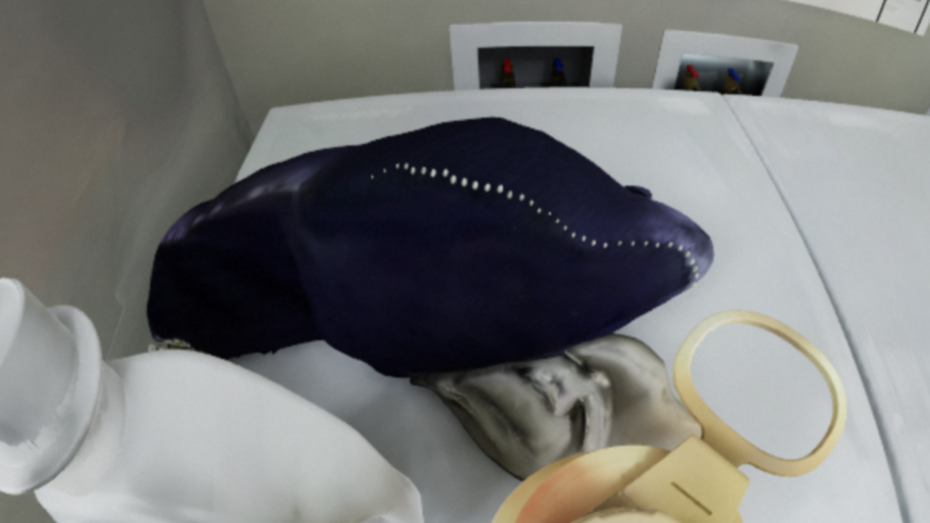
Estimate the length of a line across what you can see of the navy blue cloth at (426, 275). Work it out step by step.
Physical size ≈ 18.3 cm
Endpoints: (404, 133), (442, 372)
Size in the image = √((442 − 404)² + (372 − 133)²) = 242 px
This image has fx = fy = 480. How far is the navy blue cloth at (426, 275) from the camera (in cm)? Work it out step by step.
Distance = focal length × physical size ÷ size in the image = 480 × 18.3 ÷ 242 = 36.3 cm
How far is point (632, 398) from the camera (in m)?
0.332
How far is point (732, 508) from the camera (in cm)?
11.2
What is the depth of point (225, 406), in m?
0.142
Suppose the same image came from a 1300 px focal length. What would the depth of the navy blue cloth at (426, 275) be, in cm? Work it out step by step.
Distance = focal length × physical size ÷ size in the image = 1300 × 18.3 ÷ 242 = 98.3 cm
